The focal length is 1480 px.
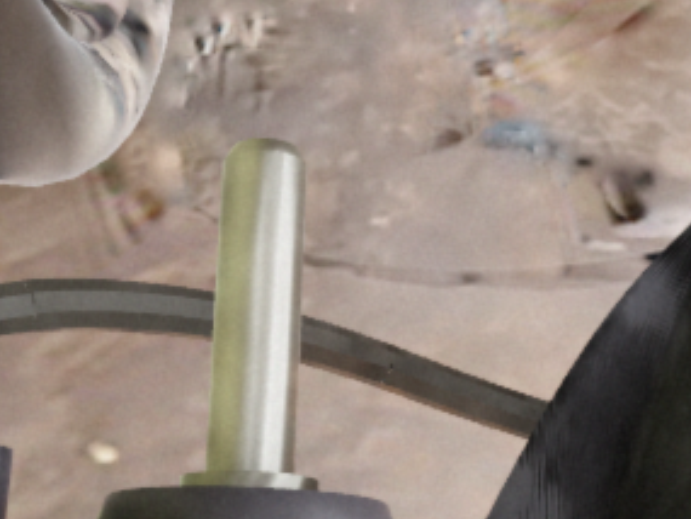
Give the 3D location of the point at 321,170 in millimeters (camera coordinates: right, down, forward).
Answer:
(-15, -55, 924)

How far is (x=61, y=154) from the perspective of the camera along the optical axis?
2.289 feet

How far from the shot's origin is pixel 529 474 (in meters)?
0.168

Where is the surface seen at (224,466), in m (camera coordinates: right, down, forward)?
(-0.008, 0.013, 0.094)

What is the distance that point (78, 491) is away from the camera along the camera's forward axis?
2.674 ft

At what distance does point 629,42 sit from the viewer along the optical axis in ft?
3.198

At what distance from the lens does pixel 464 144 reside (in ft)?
3.062

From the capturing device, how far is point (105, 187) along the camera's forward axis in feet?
3.018

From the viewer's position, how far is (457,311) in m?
0.870

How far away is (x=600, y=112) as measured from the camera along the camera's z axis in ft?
3.100

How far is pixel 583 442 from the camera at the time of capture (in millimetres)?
169

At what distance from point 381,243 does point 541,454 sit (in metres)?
0.728

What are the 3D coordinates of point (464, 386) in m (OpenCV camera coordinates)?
(0.016, 0.017, 0.193)
